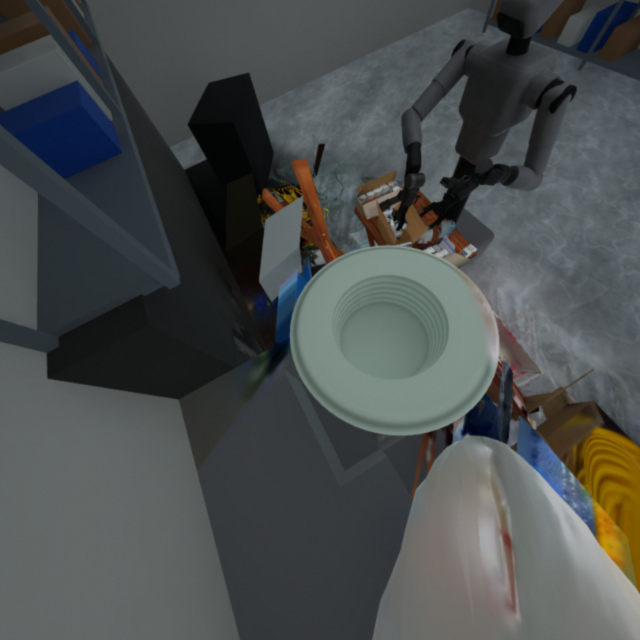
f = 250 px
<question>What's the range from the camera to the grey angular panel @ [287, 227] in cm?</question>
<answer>121.7</answer>
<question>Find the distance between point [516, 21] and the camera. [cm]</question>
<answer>80.2</answer>
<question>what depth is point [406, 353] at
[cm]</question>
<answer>79.1</answer>
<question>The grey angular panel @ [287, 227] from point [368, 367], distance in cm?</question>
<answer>80.8</answer>
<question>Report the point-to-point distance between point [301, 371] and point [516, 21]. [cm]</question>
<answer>132.0</answer>
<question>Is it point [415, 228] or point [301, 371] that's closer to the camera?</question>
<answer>point [301, 371]</answer>
